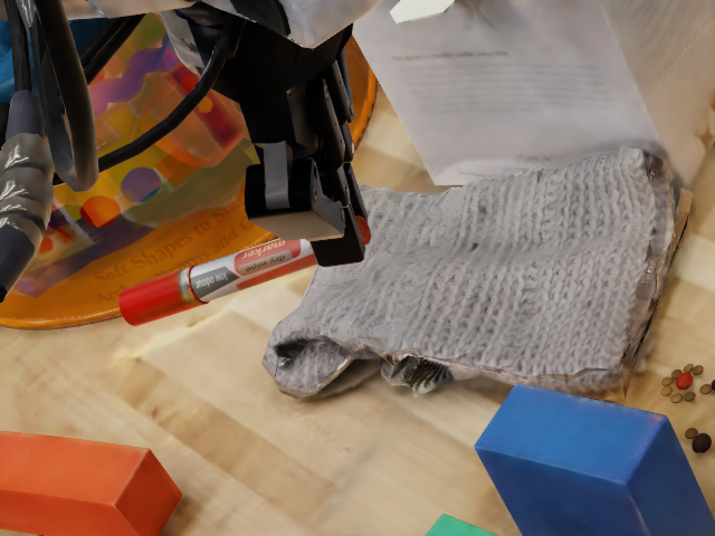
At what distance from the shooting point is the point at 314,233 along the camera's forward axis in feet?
2.51

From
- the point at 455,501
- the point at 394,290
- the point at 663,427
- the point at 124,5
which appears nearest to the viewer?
the point at 124,5

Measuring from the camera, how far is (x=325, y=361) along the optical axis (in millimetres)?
932

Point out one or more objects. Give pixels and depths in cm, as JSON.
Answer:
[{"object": "grey knitted cloth", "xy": [589, 227], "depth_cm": 92.2}, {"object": "marker", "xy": [265, 259], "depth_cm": 83.5}]

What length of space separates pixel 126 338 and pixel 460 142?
0.723 ft

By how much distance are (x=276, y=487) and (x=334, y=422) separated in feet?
0.15

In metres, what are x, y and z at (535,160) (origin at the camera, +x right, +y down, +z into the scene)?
(0.093, -0.056, 0.978)

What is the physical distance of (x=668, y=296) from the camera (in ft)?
2.94

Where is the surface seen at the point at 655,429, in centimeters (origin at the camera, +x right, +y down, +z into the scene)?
(11.7, 6.3, 73.5)

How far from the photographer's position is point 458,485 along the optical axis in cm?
86.4

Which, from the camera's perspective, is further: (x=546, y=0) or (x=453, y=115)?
(x=453, y=115)

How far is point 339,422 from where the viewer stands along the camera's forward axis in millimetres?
928

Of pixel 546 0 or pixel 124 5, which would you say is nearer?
pixel 124 5

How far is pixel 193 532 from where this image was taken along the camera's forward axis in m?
0.92

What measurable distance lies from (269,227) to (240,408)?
243 millimetres

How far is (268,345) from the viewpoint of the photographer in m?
0.95

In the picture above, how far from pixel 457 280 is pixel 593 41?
0.13 meters

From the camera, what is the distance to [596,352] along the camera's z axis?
0.86 m
